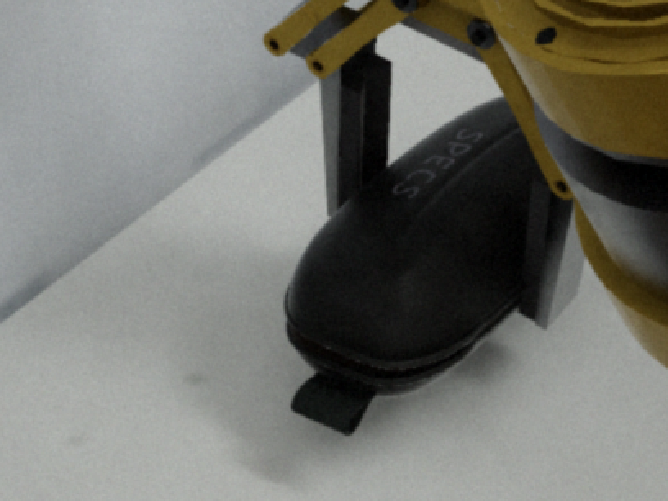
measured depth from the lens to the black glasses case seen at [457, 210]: 75.2 cm.
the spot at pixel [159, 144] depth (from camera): 87.1 cm.
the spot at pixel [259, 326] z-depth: 82.2 cm.
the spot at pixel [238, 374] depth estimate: 80.0 cm.
